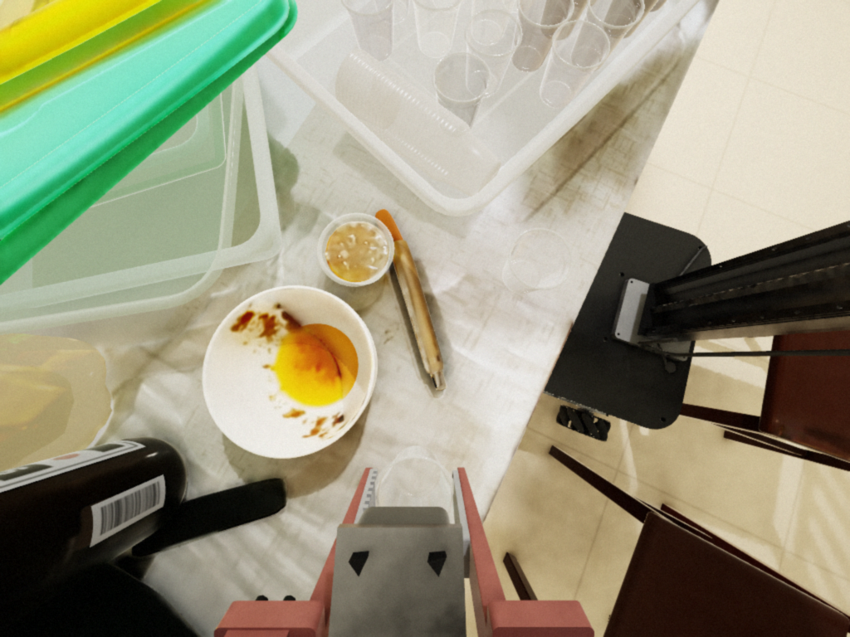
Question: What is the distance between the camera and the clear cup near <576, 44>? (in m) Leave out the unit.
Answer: 0.221

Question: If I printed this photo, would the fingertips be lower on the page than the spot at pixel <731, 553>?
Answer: no

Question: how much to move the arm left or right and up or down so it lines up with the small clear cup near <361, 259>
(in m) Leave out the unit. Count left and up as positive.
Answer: (0.042, 0.128)

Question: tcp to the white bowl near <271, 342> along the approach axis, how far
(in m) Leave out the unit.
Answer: 0.061

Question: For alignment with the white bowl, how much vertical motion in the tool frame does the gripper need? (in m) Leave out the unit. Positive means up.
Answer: 0.066

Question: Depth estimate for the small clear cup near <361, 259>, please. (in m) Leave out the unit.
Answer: 0.200

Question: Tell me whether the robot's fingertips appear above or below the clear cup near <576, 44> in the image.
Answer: below

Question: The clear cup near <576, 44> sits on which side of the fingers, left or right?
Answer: right

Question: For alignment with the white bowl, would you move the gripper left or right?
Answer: left

